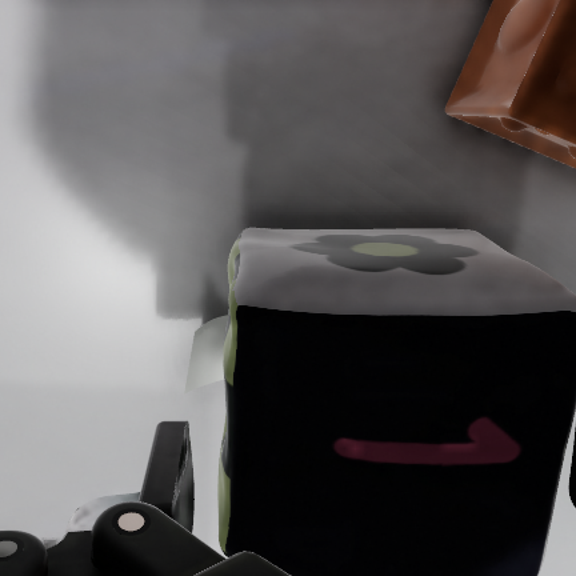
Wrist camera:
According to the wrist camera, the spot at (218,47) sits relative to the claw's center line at 91 mm up.
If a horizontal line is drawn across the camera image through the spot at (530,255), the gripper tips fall below it.
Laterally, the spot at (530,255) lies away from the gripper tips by 63 mm to the right.
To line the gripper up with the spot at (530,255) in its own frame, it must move 28 mm up.
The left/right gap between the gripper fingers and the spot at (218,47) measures 36 mm to the left.
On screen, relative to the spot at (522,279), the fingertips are lower.
